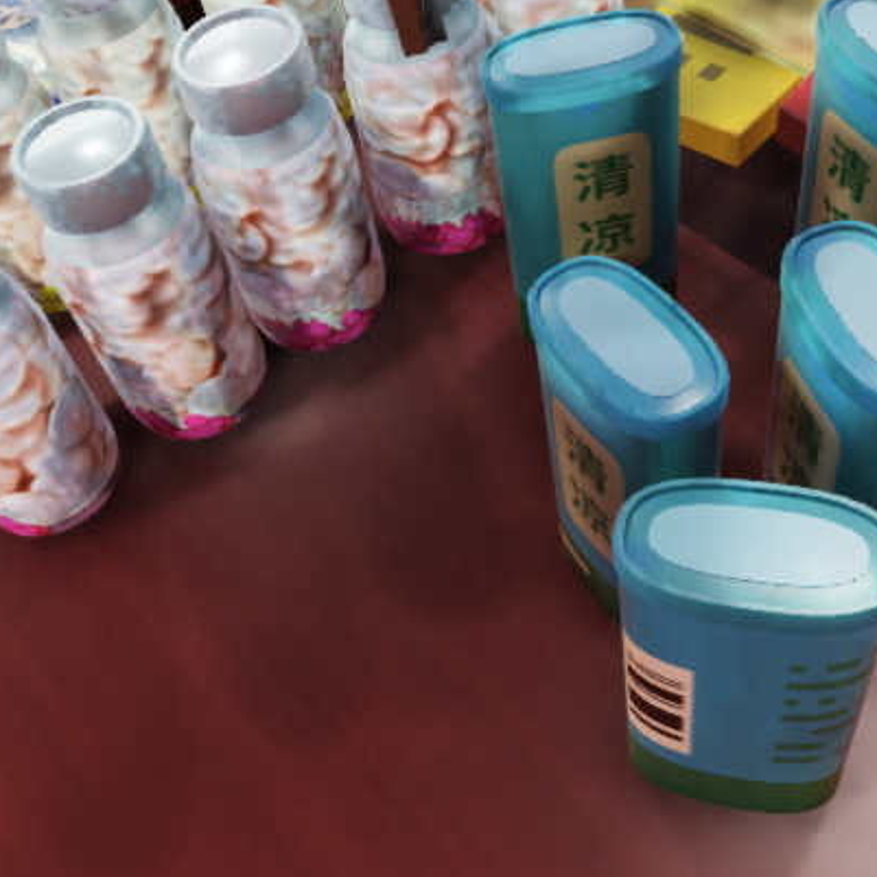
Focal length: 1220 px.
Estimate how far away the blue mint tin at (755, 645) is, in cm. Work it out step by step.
True size: about 3.7 cm
Opposite edges: (621, 623), (874, 665)
Size in pixels = sqrt((874 - 621)^2 + (665 - 623)^2) = 256 px
Distance from the camera = focal length * true size / size in pixels = 1220 * 3.7 / 256 = 17.6 cm
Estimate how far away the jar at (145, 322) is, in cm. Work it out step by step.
True size: about 3.6 cm
Opposite edges: (91, 347), (237, 282)
Size in pixels = sqrt((237 - 91)^2 + (347 - 282)^2) = 160 px
Distance from the camera = focal length * true size / size in pixels = 1220 * 3.6 / 160 = 27.4 cm
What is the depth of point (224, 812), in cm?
24.5
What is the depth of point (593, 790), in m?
0.235
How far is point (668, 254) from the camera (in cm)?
27.9
